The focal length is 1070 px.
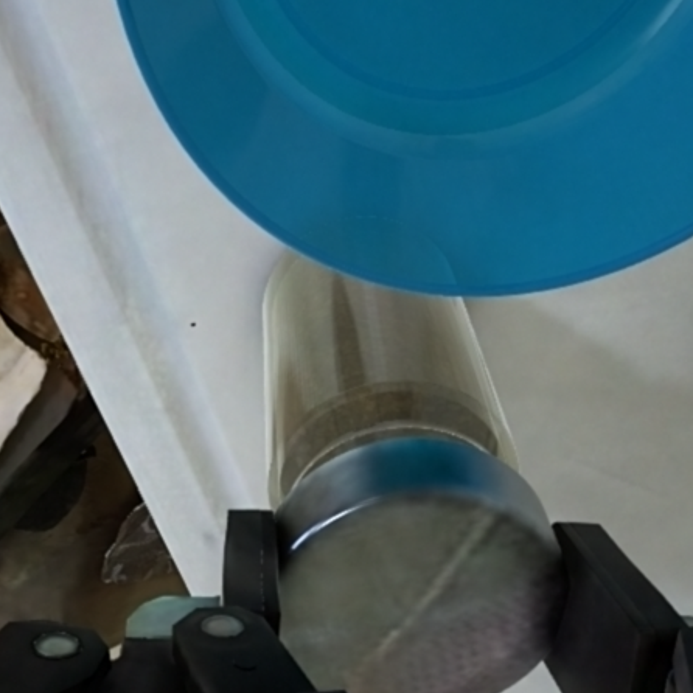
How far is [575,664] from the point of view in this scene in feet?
0.498

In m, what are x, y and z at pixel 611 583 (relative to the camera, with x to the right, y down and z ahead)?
(0.035, 0.032, 0.145)

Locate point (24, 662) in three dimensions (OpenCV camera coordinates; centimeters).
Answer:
(-3.4, 3.3, 10.6)

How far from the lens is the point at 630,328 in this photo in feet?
0.837

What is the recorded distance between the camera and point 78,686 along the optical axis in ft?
0.341

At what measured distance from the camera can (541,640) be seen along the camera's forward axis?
0.160m

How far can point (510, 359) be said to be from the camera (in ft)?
0.841

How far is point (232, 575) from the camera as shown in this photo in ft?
0.448

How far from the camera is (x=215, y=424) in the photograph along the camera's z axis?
0.850 feet

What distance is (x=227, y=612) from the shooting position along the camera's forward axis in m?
0.122

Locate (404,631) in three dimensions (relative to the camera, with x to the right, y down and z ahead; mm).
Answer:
(9, 42, 157)

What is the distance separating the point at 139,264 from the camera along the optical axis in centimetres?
23.9
